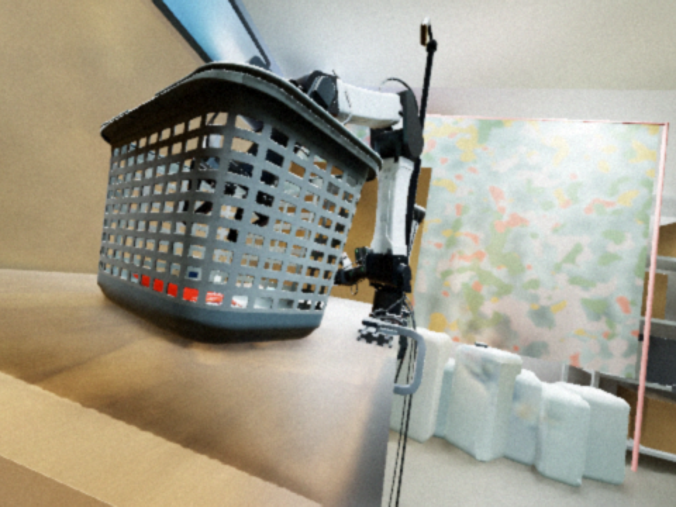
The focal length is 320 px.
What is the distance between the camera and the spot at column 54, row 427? Measured from the camera, the spot at column 54, row 427 is 151 millimetres away.
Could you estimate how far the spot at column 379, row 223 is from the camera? The spot at column 379, row 223 lies at roughly 659 millimetres from the camera.
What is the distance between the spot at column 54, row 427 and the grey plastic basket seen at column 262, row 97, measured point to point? The distance from the spot at column 54, row 427 to the grey plastic basket seen at column 262, row 97 is 302 millimetres.
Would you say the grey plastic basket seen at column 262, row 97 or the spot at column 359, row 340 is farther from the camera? Between the grey plastic basket seen at column 262, row 97 and the spot at column 359, row 340, the one lying at greater depth is the spot at column 359, row 340.
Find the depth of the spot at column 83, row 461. The z-distance from the camera to the spot at column 83, row 461 is 133 millimetres.
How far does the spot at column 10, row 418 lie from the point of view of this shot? From the lens, the spot at column 10, row 418 is about 151 millimetres away.
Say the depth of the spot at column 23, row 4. Seen from the camera, the spot at column 23, row 4 lies at a depth of 591 millimetres.
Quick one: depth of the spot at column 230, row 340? The spot at column 230, row 340 lies at roughly 347 millimetres from the camera.
